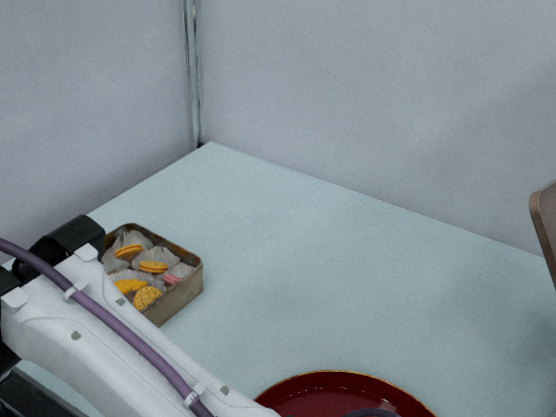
What's the z-distance of the paper cup located at 168,259 from the camera? Answer in meters. Leave out the unit. 0.929
How far is the spot at pixel 44,284 away from the spot at pixel 303,378? Answer in meters. Leave out the unit. 0.477
For my depth test, please say which of the metal cookie box located at 173,298 and the spot at pixel 124,363 is the farther object. metal cookie box located at 173,298
depth of the spot at pixel 135,298
Answer in meters. Leave out the unit. 0.817
In this picture, how far from the camera is the spot at pixel 159,341? Answer in meters. Leave out the unit. 0.320
Which is nearest the camera out of the spot at pixel 303,378 and the spot at pixel 44,284? spot at pixel 44,284
